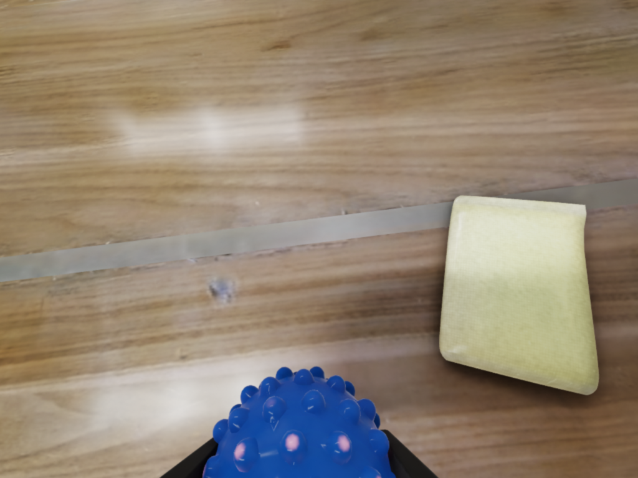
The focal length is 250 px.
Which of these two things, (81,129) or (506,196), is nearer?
(506,196)

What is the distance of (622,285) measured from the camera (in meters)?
0.158

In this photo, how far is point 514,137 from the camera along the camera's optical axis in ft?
0.614

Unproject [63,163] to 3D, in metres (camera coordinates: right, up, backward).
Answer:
(-0.202, 0.060, -0.195)

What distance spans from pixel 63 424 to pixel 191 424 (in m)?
0.078

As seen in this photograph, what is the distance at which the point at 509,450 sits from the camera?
0.453ft

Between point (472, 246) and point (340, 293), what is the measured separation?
0.287 feet

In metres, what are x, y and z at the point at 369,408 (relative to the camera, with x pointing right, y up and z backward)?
(0.017, -0.056, -0.081)

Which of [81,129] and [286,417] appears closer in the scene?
[286,417]

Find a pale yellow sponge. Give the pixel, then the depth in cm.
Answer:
(542, 327), 13.5 cm

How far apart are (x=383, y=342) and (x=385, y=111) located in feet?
0.564

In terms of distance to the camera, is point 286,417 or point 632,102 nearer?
point 286,417

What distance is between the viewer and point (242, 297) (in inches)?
6.46

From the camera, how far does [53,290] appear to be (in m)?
0.170

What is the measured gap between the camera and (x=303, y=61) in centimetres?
21.2

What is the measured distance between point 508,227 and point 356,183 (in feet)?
0.329

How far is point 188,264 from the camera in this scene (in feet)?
0.562

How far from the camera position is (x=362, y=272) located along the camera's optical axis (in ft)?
0.544
